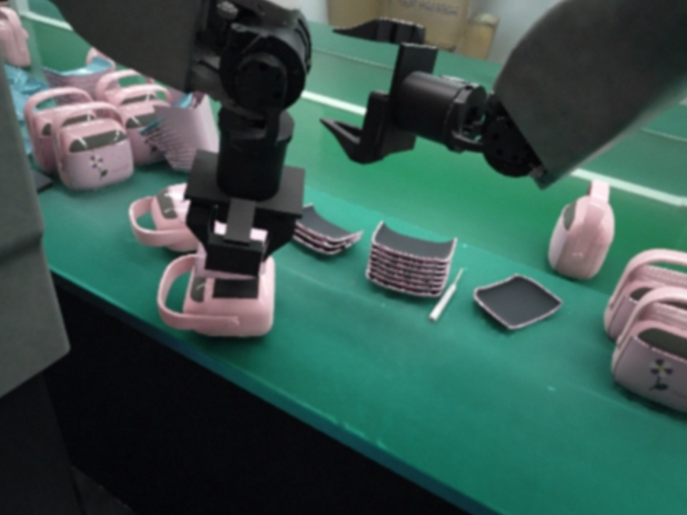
Looking at the spot at (249, 482) and the spot at (351, 40), what sits nearer the lens is the spot at (249, 482).
Seen from the camera, the spot at (315, 485) lies at a depth of 4 ft.
Between the spot at (39, 69) and the spot at (249, 482), the distance is 4 ft.
